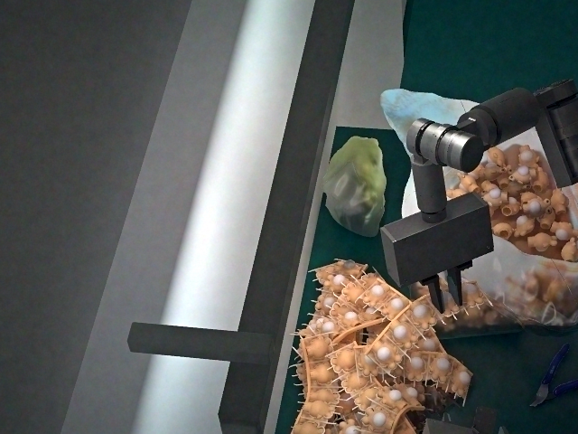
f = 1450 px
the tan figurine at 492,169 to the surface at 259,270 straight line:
3 ft
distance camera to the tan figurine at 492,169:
8 ft
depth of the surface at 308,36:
6 ft
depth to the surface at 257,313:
5 ft
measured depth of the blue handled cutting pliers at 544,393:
7 ft
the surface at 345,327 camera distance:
7 ft
